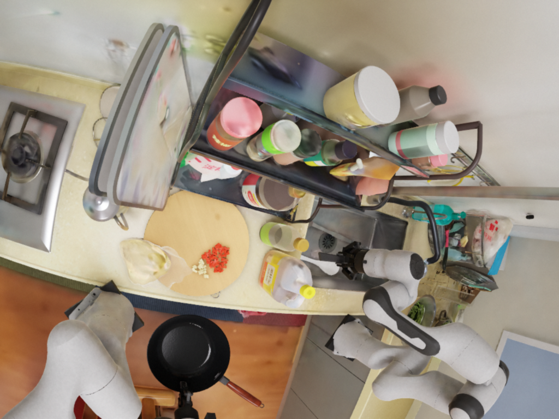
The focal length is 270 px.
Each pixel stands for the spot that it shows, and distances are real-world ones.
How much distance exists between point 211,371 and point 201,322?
0.188 m

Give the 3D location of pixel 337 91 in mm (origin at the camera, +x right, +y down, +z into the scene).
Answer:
(77, -156, 331)

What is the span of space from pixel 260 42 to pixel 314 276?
3.537 feet

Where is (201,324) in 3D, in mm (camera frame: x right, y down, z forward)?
(-269, 394, 854)

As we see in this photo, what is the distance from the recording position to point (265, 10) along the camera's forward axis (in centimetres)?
19.4

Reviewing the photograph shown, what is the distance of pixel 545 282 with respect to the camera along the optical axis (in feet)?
3.115

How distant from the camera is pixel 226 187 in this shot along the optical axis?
0.798m

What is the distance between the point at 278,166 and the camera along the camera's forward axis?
0.512m

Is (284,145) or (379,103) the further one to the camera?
(284,145)

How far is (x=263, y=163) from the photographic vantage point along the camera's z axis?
0.499 meters

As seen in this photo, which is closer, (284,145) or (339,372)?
(284,145)

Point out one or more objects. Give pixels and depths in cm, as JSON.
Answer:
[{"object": "grey panels", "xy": [312, 377], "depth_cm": 166.8}, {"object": "big cutting board", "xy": [129, 173], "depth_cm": 34.3}, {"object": "black frying pan", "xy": [198, 347], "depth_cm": 84.1}]

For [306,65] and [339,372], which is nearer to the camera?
[306,65]

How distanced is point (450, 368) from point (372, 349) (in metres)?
1.034

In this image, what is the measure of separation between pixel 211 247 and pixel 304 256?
0.535 metres

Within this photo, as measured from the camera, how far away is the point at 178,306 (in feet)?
5.078

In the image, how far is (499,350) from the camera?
105.8cm

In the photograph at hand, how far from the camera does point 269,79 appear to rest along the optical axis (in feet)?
1.075
